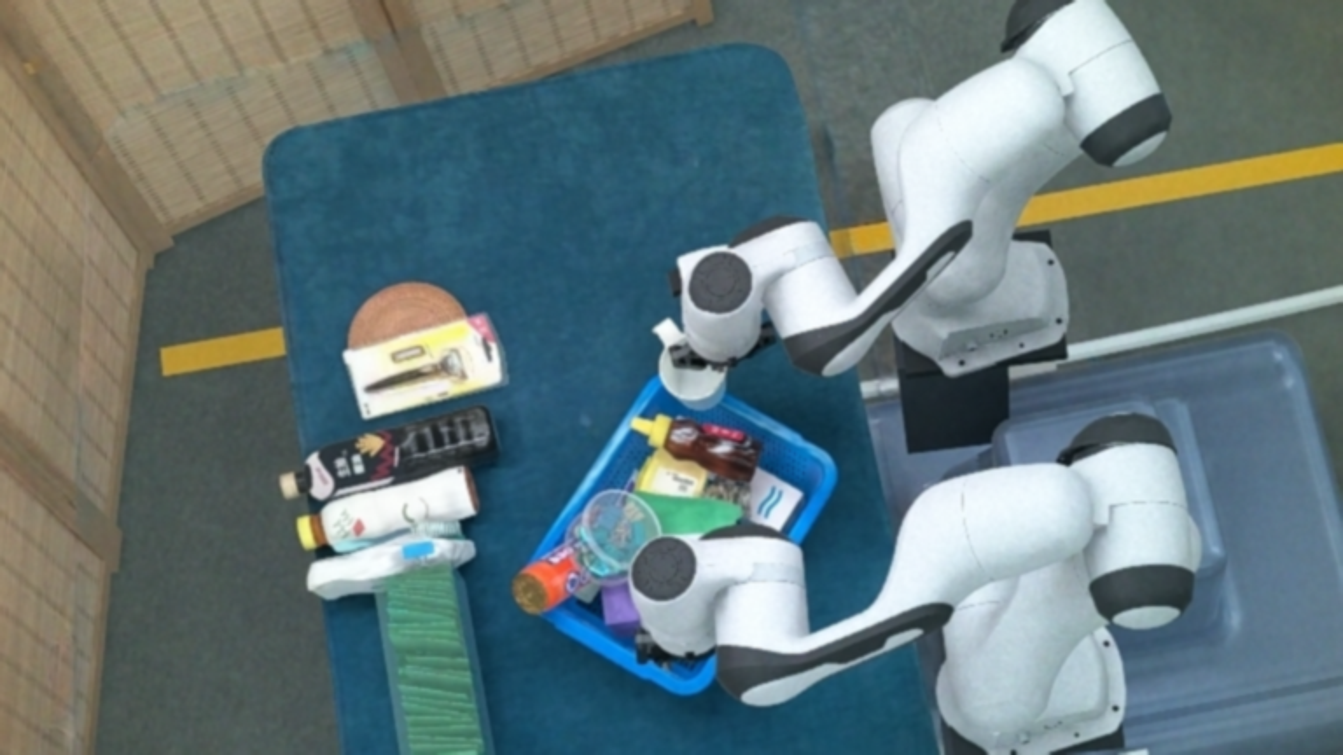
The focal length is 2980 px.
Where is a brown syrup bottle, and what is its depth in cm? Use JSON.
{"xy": [693, 446], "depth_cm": 361.4}
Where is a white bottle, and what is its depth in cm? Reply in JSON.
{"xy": [347, 519], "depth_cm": 369.4}
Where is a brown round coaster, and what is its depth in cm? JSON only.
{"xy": [389, 304], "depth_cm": 385.1}
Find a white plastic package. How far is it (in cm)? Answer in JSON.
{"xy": [410, 549], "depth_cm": 360.8}
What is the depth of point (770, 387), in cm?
375.8
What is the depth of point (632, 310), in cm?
381.6
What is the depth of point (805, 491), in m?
3.690
